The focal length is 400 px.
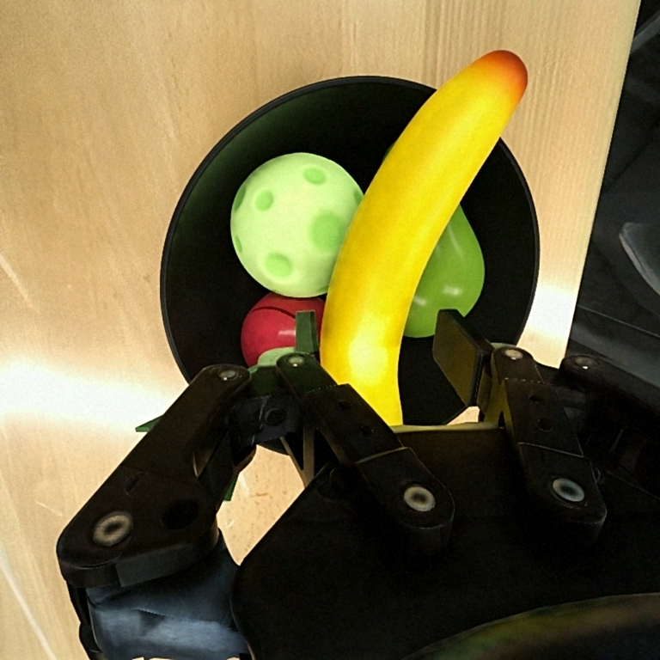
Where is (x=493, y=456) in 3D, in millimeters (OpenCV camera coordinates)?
(34, 26, 83)

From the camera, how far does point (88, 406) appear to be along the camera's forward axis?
23.9 cm

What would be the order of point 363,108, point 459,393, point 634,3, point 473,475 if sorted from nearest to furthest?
point 473,475, point 459,393, point 363,108, point 634,3

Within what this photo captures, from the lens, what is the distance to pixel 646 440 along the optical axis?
9.8cm

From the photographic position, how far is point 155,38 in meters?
0.18

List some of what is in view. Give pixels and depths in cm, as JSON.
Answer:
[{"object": "yellow banana", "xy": [414, 187], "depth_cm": 13.5}]

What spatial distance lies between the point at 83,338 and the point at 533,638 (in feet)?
0.81

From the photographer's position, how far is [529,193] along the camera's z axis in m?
0.17

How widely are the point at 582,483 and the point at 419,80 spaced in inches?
8.31

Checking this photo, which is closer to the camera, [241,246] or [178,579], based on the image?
[178,579]

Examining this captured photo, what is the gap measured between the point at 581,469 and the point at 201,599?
0.222 feet

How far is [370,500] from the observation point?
68 mm

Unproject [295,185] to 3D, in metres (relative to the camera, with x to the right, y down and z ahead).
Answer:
(-0.014, -0.057, 0.159)

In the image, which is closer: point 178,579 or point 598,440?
point 178,579

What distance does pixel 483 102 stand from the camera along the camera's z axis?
129 mm

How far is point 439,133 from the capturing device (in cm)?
13.2

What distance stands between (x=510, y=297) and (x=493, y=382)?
10.6 cm

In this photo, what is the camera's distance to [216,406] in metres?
0.09
